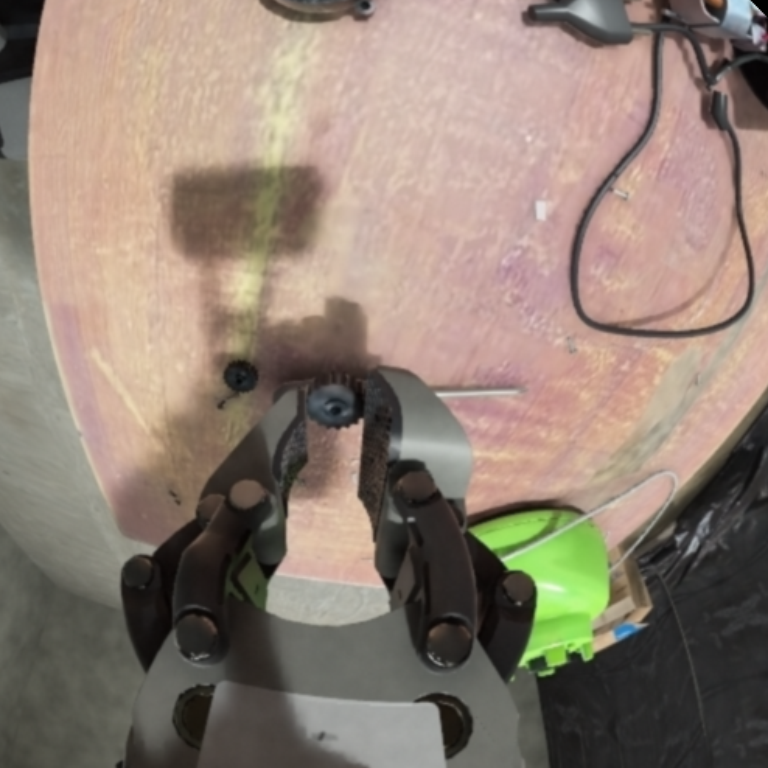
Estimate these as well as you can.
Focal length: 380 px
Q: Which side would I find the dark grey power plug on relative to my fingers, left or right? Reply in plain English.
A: Right.
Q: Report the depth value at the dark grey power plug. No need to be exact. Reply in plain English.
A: I'd estimate 0.09 metres.
